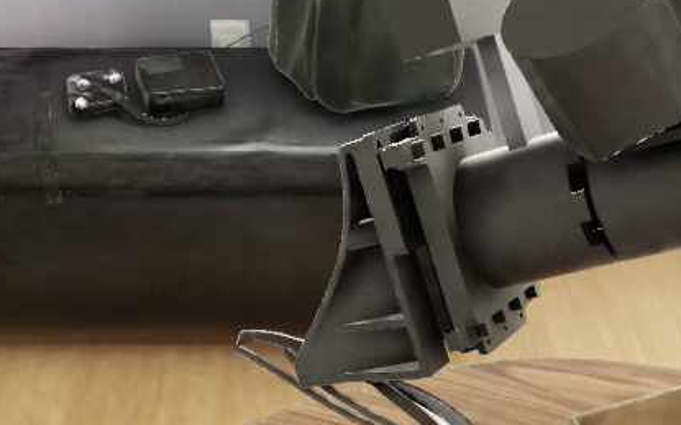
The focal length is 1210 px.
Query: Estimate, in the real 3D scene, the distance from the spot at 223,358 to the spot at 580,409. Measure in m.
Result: 1.55 m
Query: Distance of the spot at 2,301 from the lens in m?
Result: 2.18 m
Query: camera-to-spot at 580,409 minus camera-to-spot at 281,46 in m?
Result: -1.43 m
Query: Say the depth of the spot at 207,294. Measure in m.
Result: 2.19 m
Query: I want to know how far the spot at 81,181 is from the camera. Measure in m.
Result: 2.03 m
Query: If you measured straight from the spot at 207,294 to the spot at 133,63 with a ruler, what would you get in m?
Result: 0.45 m
